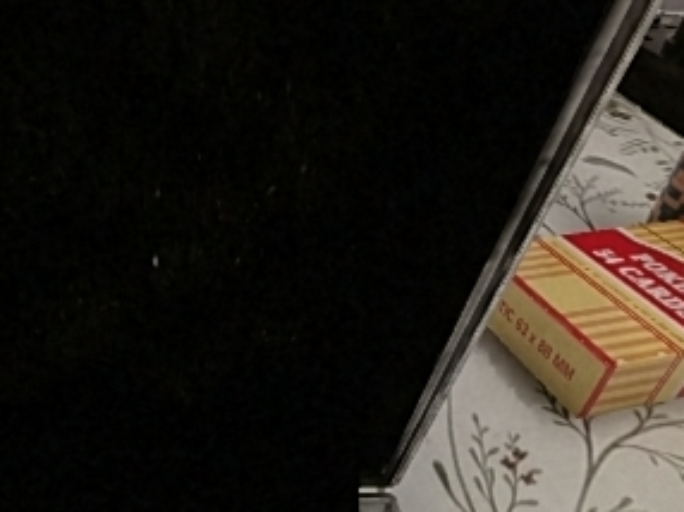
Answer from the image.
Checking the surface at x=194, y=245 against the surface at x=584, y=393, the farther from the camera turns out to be the surface at x=584, y=393.
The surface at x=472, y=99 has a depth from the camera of 8.0 cm.
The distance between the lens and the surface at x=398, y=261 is 9.3 cm.
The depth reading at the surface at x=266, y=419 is 11.2 cm.
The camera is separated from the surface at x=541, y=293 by 20.5 cm.
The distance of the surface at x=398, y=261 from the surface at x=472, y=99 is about 2.4 cm.
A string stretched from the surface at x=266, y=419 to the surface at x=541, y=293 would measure 12.1 cm.
